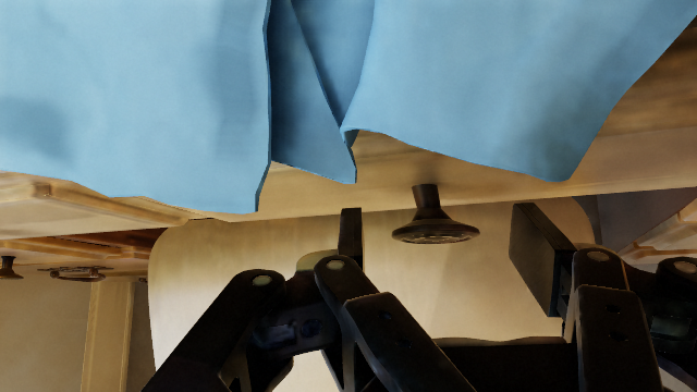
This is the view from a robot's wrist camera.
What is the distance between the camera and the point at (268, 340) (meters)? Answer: 0.121 meters.
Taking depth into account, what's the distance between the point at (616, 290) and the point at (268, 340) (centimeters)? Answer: 8.1 centimeters.
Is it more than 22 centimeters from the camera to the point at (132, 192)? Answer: No.
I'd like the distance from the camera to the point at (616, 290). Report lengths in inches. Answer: 4.0 inches.
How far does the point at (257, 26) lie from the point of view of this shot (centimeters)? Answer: 8.5 centimeters.
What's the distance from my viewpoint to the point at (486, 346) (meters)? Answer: 0.097 meters.
